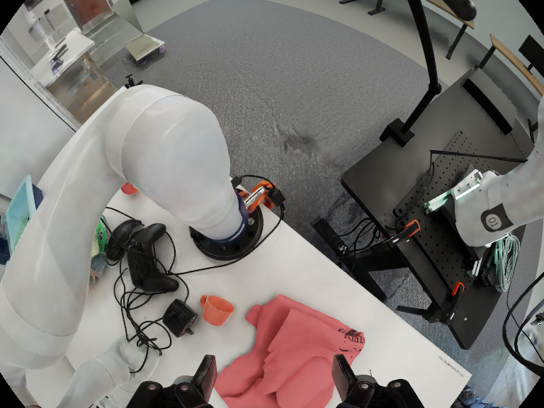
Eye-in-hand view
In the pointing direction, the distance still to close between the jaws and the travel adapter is 217 millimetres.
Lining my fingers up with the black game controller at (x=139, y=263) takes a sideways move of 281 millimetres left.
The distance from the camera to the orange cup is 357 millimetres.
